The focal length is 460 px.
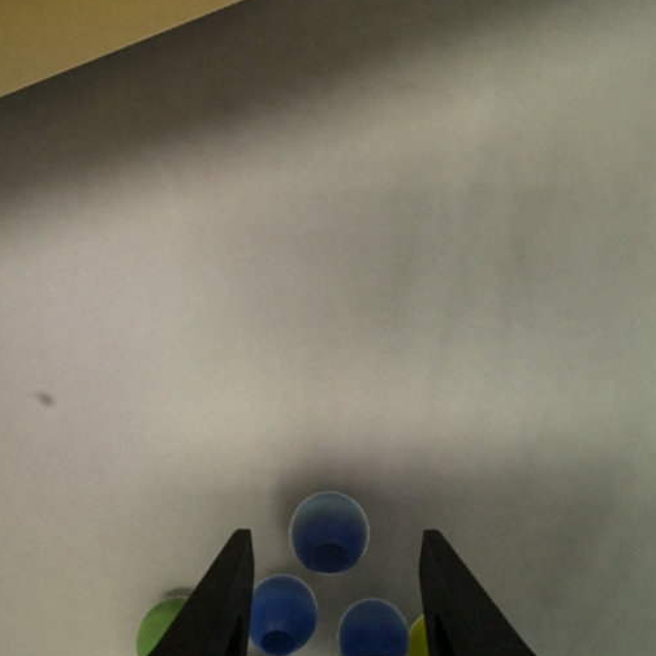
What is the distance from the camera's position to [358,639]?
0.377 feet

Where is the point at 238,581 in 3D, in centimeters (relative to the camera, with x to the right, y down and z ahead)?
(-1.6, 4.6, 8.4)

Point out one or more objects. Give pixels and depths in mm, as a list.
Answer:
- blue bead [315,523]: 103 mm

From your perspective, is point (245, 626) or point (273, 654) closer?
point (245, 626)

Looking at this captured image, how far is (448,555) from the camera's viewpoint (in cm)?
8.7

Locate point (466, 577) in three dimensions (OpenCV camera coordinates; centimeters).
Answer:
(2.4, 4.3, 8.0)

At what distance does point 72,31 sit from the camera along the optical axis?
60 mm

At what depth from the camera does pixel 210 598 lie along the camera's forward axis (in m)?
0.075

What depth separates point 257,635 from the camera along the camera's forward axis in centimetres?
11.2

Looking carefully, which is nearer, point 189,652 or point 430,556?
point 189,652

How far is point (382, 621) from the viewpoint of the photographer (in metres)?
0.117

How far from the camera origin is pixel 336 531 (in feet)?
0.334

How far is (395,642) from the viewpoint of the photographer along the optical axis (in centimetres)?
11.5

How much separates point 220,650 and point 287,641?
5.2cm

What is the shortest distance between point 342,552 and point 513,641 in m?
0.048

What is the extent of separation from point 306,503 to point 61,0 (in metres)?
0.099

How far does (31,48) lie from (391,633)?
0.138 meters
